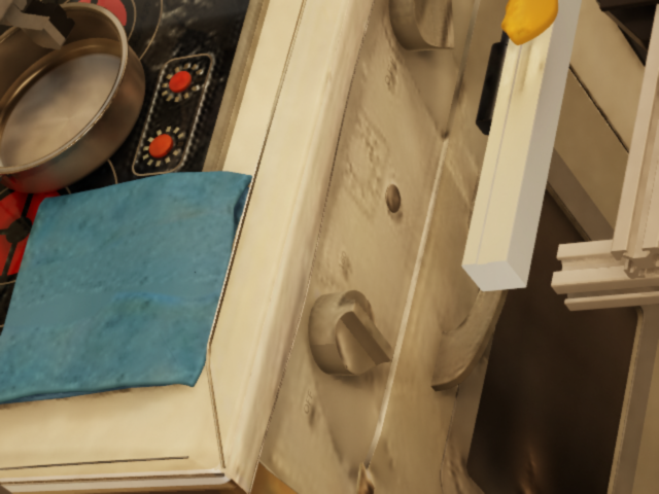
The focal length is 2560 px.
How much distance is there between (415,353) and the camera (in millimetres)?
1215

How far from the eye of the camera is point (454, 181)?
4.149 feet

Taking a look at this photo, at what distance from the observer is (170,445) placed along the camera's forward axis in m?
1.079

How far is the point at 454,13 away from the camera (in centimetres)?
128.8

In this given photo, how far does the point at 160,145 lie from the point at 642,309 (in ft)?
1.244

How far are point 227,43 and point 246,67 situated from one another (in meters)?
0.020

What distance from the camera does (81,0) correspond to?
126.6 centimetres

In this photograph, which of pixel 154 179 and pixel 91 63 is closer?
pixel 154 179

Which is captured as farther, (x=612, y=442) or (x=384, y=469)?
(x=612, y=442)

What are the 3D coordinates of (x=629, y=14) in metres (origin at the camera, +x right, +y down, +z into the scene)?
(0.125, -0.097, 1.063)

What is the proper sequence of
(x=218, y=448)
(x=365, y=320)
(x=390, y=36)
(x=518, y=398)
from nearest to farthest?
(x=218, y=448) → (x=365, y=320) → (x=390, y=36) → (x=518, y=398)

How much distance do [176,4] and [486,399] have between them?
0.823 feet

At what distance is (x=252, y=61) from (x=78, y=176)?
0.097 m

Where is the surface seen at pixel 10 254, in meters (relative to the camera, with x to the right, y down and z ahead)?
(-0.148, 0.004, 1.188)

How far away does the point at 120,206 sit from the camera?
115.7cm

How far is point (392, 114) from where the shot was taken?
1.223m

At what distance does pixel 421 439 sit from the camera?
1.213 m

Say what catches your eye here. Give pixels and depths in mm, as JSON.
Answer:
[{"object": "round control knob", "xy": [357, 345], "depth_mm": 1143}]
